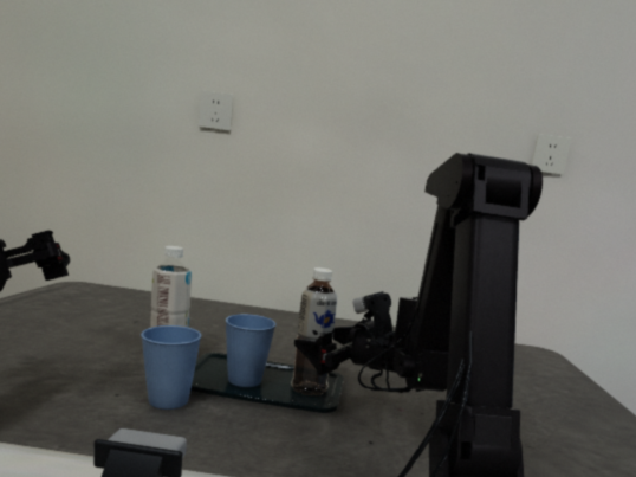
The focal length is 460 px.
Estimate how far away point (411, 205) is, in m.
1.214
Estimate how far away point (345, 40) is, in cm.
114.0
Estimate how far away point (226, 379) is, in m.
0.786
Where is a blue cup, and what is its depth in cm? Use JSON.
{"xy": [174, 391], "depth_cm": 66.1}
